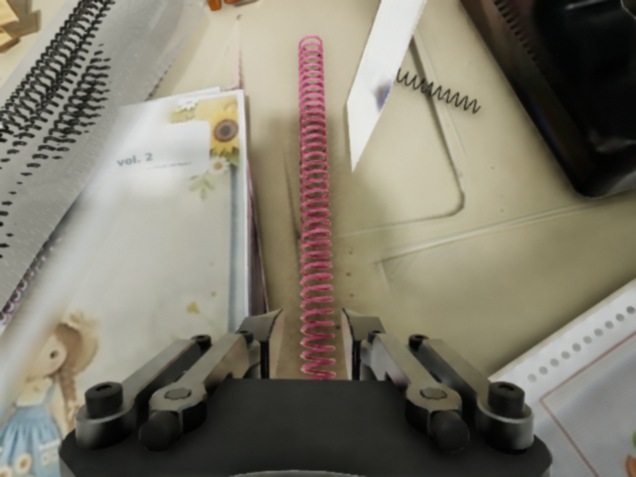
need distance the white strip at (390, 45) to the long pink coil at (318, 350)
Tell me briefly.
Roughly 168 millimetres in a straight line.

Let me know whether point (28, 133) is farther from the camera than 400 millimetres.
no

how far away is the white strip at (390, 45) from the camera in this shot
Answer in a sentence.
The white strip at (390, 45) sits about 215 millimetres away.

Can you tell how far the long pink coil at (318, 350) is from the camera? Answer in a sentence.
Its depth is about 179 millimetres.

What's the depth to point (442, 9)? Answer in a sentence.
The camera is 271 millimetres from point (442, 9).

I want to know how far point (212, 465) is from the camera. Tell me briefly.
Somewhere near 67 millimetres.

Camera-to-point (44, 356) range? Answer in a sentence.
I'd say 190 millimetres.

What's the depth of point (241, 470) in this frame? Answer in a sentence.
Its depth is about 66 millimetres.

